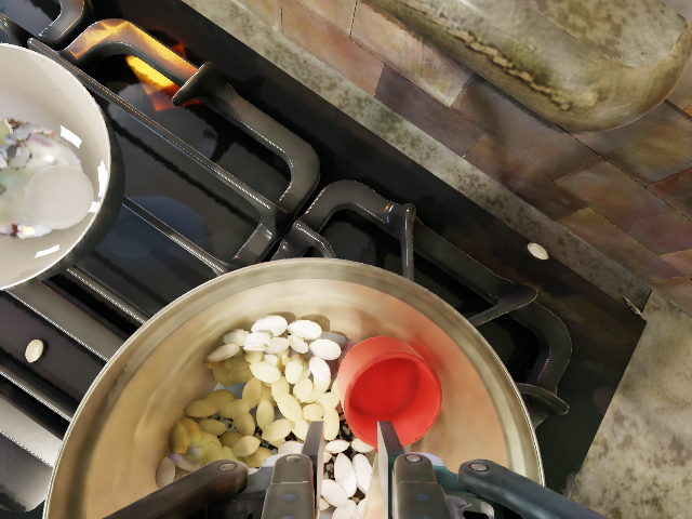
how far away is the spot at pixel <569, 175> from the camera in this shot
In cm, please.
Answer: Around 28.2cm
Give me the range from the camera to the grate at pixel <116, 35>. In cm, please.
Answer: Around 28.7cm
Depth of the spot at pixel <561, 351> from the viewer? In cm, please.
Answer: Around 28.4cm
